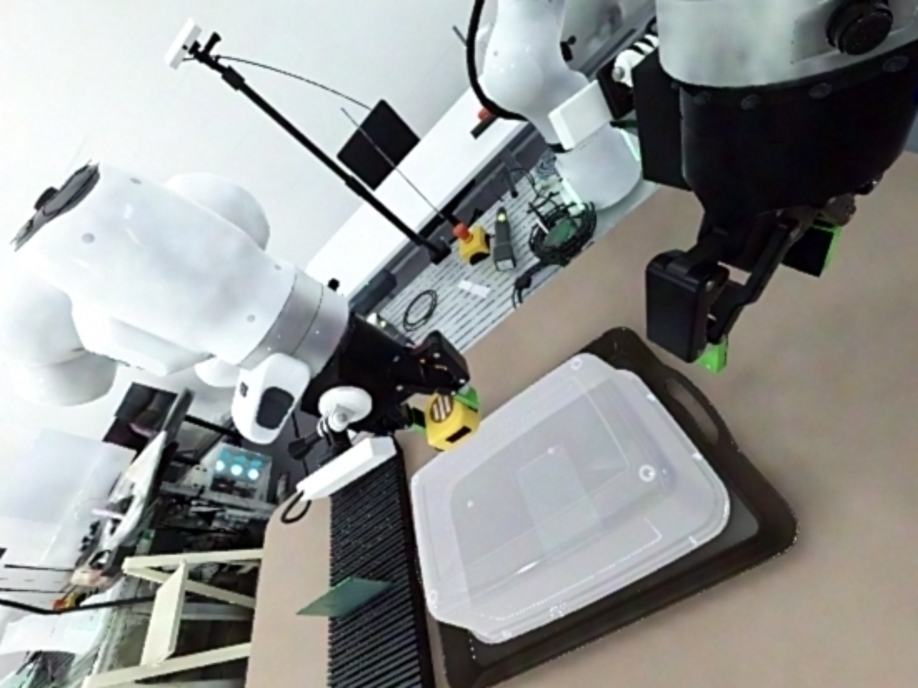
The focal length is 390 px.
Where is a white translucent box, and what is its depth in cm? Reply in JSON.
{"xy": [495, 523], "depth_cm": 39.9}
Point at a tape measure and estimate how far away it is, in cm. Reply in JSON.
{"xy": [454, 425], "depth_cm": 40.4}
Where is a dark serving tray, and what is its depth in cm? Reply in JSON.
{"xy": [468, 668], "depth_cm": 44.3}
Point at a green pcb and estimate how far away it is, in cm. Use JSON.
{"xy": [339, 603], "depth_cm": 55.8}
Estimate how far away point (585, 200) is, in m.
0.83
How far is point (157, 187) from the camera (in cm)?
23.7
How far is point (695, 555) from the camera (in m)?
0.36
